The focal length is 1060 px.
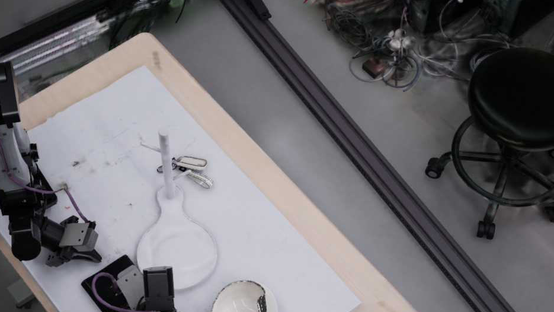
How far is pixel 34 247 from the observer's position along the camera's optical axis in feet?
6.817

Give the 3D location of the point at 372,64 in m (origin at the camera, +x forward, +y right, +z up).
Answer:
(3.316, 0.299, 0.283)

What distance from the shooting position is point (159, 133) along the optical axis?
2.110m

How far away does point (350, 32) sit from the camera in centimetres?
339.7

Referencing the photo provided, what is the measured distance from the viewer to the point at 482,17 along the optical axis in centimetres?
345.9

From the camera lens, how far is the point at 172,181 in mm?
2265

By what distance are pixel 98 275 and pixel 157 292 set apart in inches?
4.52

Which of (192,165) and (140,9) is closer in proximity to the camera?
(192,165)

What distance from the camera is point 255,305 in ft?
7.163

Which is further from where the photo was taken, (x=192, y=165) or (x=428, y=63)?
(x=428, y=63)

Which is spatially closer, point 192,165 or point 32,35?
point 192,165

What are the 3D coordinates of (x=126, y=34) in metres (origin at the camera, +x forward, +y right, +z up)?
(3.340, -0.473, 0.381)

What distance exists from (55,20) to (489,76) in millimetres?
1387

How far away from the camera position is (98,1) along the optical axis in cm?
338.5

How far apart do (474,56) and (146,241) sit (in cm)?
149.2

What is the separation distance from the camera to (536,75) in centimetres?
278.8

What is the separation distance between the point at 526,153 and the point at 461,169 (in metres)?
0.211
